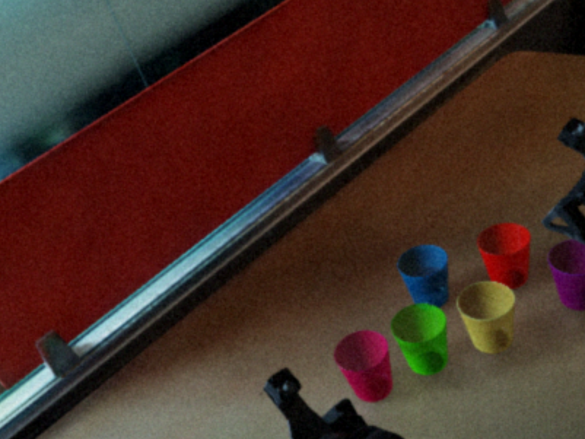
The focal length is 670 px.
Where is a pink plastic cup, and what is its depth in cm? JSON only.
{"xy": [359, 355], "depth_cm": 99.0}
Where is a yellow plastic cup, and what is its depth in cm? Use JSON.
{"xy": [483, 305], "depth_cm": 98.5}
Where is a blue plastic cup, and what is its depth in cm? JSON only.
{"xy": [431, 264], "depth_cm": 108.5}
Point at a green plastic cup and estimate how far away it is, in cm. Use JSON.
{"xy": [425, 350], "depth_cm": 92.6}
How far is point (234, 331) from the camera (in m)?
1.189
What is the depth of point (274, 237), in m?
1.395
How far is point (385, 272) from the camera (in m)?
1.179
